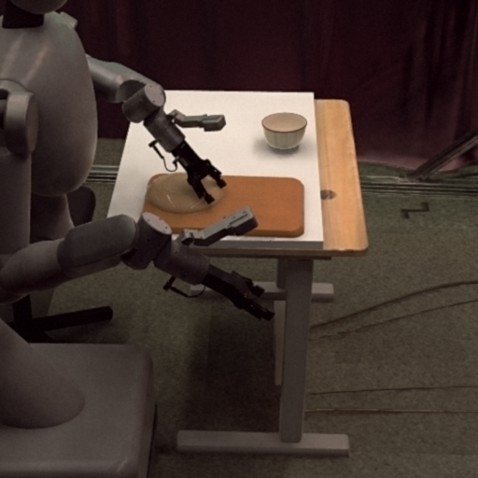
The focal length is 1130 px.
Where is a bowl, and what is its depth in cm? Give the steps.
Position in the image: (286, 132)
Opposite edges: (263, 131), (305, 131)
Apparent span = 305 - 263 = 42 px
Physical span ≈ 10.6 cm
Depth = focal length * physical span / apparent span = 1130 * 10.6 / 42 = 285.2 cm
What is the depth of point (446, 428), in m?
2.960
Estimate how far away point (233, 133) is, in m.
2.951
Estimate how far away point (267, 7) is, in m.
4.021
